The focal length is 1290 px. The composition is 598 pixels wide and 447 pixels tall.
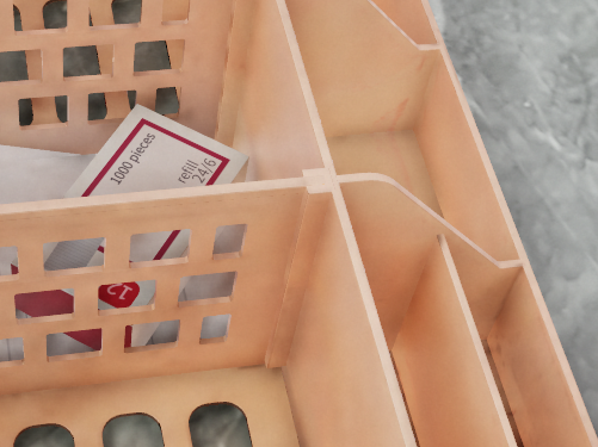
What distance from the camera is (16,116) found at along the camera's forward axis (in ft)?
1.247

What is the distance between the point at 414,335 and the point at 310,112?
0.252ft

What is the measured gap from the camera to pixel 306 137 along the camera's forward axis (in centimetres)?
31.8

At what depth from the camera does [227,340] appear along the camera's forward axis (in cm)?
35.3

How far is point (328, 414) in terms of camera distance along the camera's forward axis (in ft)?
1.063

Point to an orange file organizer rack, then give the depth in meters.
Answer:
(449,411), 0.335 meters

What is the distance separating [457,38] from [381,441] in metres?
0.217

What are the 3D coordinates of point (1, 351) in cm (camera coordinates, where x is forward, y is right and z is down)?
(35.7, -8.3, 3.6)

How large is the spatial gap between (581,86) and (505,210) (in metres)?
0.111

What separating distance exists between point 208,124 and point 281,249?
0.093 meters

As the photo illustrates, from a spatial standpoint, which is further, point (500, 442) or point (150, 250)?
point (150, 250)

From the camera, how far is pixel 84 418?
13.81 inches

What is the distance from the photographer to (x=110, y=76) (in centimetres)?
37.6

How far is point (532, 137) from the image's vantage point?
1.442ft

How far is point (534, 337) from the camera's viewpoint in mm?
351

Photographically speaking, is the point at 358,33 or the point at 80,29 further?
the point at 358,33

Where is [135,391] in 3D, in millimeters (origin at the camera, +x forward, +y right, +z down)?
(358, -45, 47)
